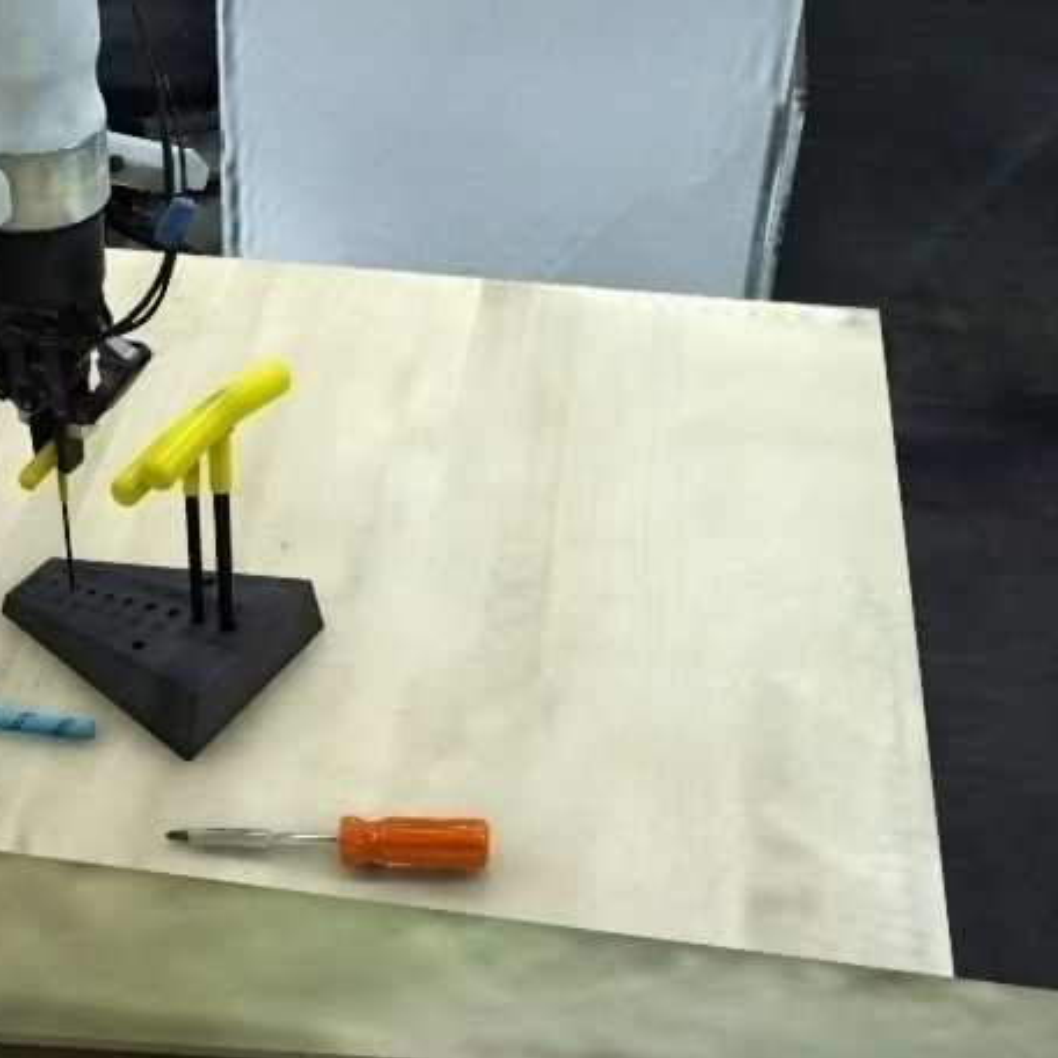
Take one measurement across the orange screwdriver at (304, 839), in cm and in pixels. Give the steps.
Physical span ≈ 19.1 cm
Edges: (167, 837), (491, 843)
Span in pixels = √((491 − 167)² + (843 − 837)²) = 324 px
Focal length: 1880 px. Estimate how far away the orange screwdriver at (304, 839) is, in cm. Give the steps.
Depth = focal length × physical span ÷ span in pixels = 1880 × 19.1 ÷ 324 = 110.8 cm
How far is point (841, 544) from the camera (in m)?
1.317
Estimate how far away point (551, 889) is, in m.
1.077
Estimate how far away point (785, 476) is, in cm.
137.9
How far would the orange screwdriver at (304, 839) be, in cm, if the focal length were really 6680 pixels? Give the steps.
Depth = focal length × physical span ÷ span in pixels = 6680 × 19.1 ÷ 324 = 393.8 cm
